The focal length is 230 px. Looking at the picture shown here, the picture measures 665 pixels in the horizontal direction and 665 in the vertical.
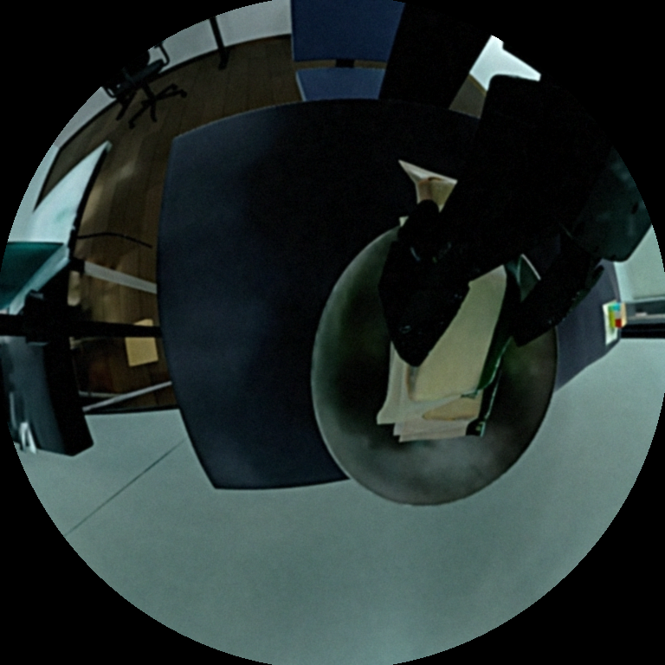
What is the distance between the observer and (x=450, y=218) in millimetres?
65

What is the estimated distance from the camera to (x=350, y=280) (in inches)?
7.82

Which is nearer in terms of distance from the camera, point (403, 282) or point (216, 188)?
point (403, 282)

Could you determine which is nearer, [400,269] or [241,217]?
[400,269]

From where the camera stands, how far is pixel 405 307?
81 millimetres

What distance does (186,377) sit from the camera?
0.293 m

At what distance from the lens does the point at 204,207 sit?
0.297 meters

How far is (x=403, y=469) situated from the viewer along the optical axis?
0.221 metres

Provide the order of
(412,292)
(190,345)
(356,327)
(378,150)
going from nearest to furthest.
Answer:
(412,292), (356,327), (190,345), (378,150)

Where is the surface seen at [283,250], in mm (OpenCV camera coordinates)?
(-68, -113, 304)

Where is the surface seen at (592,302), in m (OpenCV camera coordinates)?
(0.703, -0.081, 0.338)

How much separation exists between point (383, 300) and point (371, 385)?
0.627ft

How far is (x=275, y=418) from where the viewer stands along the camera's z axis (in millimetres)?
300

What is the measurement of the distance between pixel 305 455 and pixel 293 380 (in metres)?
0.113

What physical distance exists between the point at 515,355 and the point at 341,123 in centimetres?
48.5

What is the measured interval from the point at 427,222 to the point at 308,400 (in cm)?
27.3

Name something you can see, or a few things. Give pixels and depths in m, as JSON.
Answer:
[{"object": "wrapped bread pack", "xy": [444, 422], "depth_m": 0.198}]

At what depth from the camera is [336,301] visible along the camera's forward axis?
195 millimetres
